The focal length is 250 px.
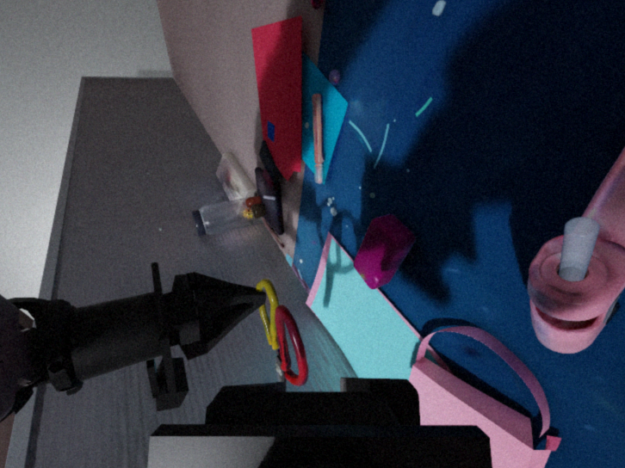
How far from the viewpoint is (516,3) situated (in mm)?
156

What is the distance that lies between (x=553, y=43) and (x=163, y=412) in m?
0.585

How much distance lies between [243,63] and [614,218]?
0.647m

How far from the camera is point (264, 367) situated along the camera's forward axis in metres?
0.447

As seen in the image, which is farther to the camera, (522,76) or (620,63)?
(522,76)

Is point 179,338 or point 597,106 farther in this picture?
point 179,338

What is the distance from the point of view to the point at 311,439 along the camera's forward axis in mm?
74

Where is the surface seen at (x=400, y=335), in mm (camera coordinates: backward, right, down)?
(-322, 113, 131)

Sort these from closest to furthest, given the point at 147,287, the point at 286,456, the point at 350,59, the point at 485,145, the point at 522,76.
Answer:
the point at 286,456
the point at 522,76
the point at 485,145
the point at 350,59
the point at 147,287

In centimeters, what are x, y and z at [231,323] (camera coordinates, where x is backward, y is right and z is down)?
(-24.9, -8.3, 9.1)

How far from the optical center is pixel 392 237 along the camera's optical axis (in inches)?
10.09

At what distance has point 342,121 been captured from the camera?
12.45 inches

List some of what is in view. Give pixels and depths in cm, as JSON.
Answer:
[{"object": "magenta block", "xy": [386, 234], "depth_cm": 26.2}, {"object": "scissors", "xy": [281, 312], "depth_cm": 20.5}, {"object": "black rounded rectangular slab", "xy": [275, 215], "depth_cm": 58.6}, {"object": "white box", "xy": [226, 174], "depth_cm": 78.7}, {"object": "red paper", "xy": [287, 113], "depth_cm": 42.6}, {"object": "pink hot glue gun", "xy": [596, 262], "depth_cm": 9.1}]

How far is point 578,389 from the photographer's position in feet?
0.590

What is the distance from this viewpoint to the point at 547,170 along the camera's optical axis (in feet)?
0.537

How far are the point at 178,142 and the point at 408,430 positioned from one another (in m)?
1.192

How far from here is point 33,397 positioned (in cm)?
36.5

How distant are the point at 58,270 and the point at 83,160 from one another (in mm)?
510
